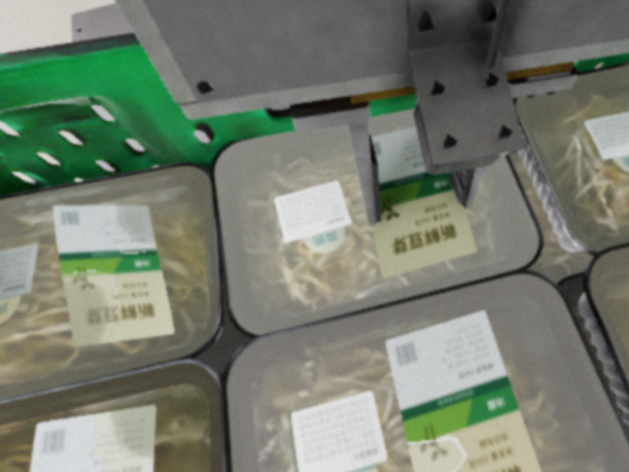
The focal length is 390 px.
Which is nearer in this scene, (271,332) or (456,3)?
(456,3)

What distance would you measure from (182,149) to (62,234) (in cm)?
8.4

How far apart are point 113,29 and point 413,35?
930mm

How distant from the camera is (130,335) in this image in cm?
23.0

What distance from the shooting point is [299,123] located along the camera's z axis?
0.135 metres

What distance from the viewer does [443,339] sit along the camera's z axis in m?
0.190

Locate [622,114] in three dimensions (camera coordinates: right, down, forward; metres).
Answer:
(0.201, -0.079, 0.217)

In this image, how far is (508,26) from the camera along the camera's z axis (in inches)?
4.08

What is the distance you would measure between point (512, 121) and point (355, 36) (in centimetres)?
5.0

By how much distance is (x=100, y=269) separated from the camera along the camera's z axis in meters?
0.250

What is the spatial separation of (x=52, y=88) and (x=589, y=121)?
29.9 centimetres

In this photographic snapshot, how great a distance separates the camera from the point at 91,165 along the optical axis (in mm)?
286

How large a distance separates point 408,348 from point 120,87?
19.5 cm

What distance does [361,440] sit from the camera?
0.181 m

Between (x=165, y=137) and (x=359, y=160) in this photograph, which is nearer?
(x=359, y=160)

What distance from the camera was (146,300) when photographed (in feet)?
0.775

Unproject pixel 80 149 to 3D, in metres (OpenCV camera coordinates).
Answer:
(-0.137, -0.054, 0.271)

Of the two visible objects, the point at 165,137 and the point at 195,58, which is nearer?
the point at 195,58

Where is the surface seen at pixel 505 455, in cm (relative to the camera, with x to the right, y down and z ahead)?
(8.8, 9.9, 16.4)

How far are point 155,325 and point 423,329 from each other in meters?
0.142

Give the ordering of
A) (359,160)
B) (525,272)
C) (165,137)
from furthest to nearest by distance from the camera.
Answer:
(165,137) → (525,272) → (359,160)

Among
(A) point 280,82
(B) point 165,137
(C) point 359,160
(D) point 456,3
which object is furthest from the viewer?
(B) point 165,137

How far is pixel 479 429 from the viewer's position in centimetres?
17.1
